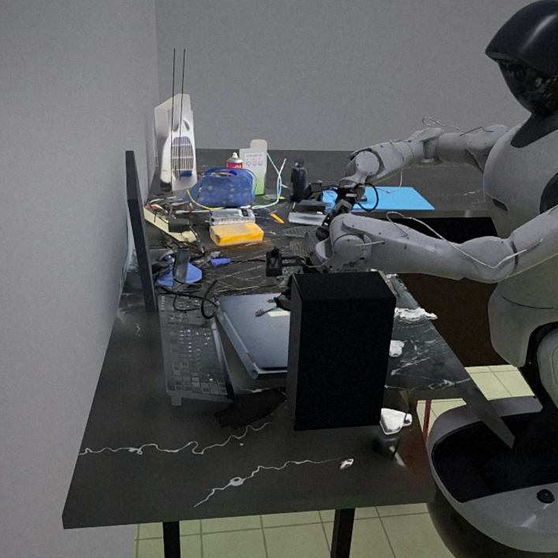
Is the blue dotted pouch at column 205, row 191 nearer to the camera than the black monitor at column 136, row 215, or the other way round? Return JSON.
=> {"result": "black monitor"}
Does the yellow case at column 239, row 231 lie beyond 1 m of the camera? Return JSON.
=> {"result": true}
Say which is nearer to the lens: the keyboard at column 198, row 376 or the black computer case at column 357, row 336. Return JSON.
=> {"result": "black computer case"}
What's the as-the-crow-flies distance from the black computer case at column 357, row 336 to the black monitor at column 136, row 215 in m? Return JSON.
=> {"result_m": 0.59}
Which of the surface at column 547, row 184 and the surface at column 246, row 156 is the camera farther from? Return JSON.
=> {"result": "surface at column 246, row 156"}
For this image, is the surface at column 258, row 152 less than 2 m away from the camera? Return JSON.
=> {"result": false}
